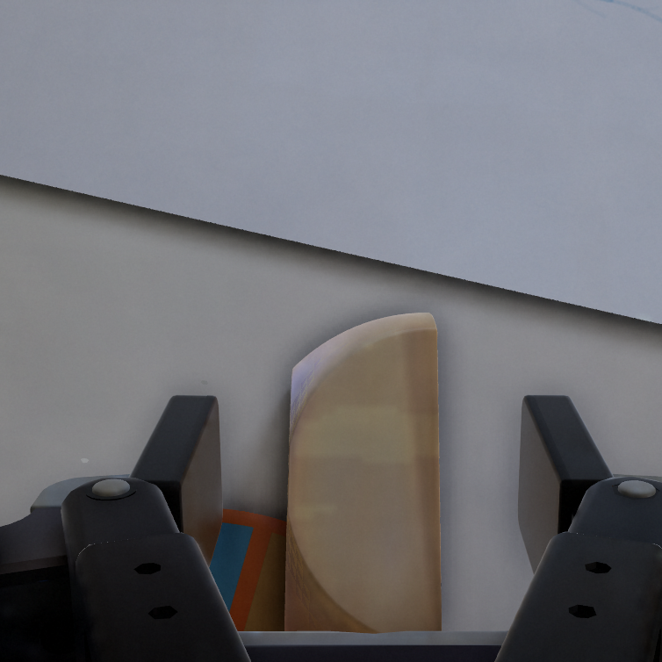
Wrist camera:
Which of the spot at pixel (543, 235) or the spot at pixel (105, 37) is nearest the gripper's fingertips? Tell me briefly.
Answer: Closer one's the spot at pixel (543, 235).
